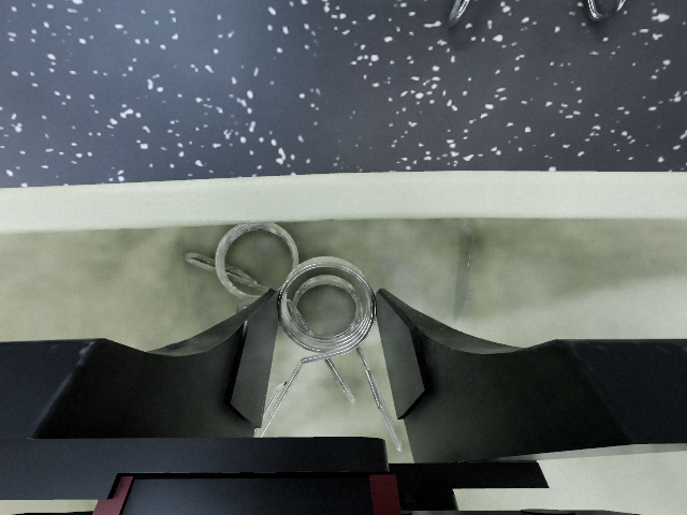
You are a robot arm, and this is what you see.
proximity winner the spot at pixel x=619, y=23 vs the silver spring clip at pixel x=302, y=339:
the silver spring clip at pixel x=302, y=339
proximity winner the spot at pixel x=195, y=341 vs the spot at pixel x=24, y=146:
the spot at pixel x=195, y=341
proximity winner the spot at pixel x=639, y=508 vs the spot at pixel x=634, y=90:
the spot at pixel x=639, y=508
